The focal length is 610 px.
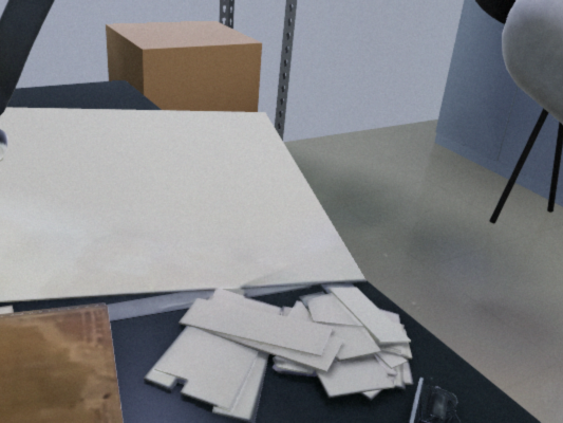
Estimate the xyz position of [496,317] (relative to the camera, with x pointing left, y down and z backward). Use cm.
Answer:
(-74.8, 36.9, -213.9)

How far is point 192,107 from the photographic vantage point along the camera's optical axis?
1.738 meters

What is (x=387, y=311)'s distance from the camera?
0.694 meters

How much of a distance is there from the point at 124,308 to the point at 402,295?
1.664 metres

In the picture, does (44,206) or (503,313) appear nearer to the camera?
(44,206)

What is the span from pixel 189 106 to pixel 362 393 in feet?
4.246

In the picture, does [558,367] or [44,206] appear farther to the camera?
[558,367]

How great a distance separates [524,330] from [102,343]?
1853mm

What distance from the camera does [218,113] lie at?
124.7 centimetres

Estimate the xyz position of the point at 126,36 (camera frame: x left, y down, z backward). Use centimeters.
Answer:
(43.4, -48.9, -168.7)

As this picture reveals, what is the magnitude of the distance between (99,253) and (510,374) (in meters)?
1.531

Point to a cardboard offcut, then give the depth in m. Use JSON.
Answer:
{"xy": [357, 344], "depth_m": 0.624}

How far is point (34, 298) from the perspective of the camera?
66.1cm

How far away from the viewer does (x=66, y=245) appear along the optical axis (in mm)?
759

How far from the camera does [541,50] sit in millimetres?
294

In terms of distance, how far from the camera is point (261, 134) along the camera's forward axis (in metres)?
1.164

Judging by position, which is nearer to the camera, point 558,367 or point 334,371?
point 334,371

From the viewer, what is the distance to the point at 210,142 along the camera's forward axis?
3.632 ft
